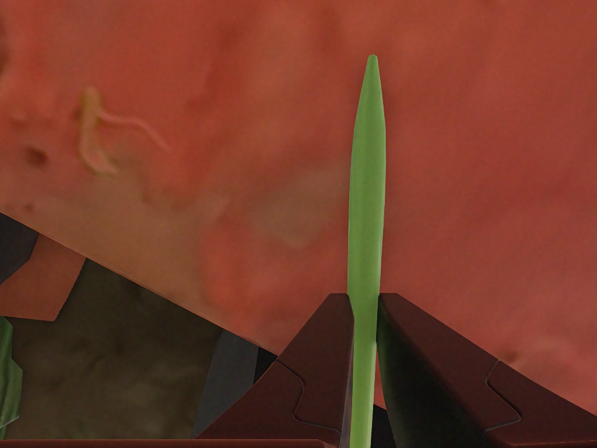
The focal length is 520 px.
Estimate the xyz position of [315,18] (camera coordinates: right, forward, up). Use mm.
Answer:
(4, 117, 46)

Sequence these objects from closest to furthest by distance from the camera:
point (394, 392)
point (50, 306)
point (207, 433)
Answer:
point (207, 433)
point (394, 392)
point (50, 306)

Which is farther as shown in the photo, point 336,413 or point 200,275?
point 200,275

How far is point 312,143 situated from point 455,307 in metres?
0.06

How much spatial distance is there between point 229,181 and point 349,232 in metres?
0.04

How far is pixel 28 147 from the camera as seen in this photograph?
0.13 m

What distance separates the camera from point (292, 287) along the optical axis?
143 mm

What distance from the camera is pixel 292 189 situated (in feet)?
0.43

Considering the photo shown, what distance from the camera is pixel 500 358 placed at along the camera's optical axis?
0.15m

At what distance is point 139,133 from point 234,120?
24 mm

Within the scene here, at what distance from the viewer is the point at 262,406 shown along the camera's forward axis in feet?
0.20

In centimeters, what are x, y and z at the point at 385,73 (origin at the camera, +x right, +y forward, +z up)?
(2.0, 12.2, 3.5)

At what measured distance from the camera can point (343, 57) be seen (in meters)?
0.12

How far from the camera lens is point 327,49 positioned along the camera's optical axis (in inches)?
4.71

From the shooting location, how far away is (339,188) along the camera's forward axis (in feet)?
0.43

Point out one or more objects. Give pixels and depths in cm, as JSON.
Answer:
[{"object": "green leaf", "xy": [372, 166], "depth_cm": 9.4}]

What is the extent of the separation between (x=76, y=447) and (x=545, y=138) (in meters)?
0.12

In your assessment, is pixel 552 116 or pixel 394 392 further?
pixel 552 116
